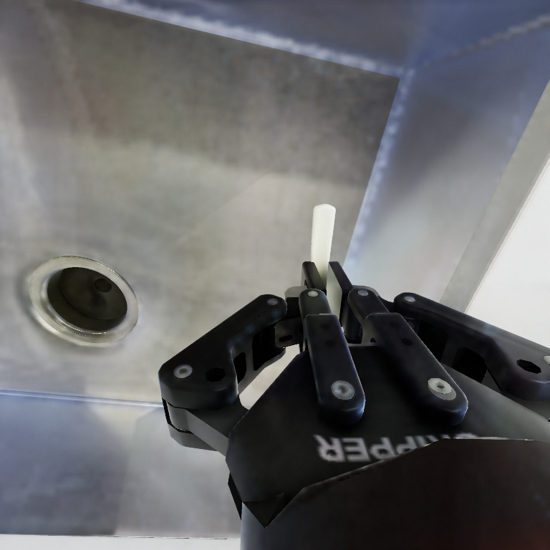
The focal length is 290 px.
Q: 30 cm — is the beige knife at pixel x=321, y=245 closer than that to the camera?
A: yes
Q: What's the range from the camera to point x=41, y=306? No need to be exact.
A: 32 cm
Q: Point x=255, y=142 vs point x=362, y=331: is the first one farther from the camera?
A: yes
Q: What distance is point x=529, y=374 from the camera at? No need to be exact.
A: 8 cm
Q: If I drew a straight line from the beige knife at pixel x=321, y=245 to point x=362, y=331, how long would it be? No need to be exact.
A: 5 cm
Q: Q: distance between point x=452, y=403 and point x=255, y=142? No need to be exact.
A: 24 cm
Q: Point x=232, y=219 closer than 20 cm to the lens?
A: no
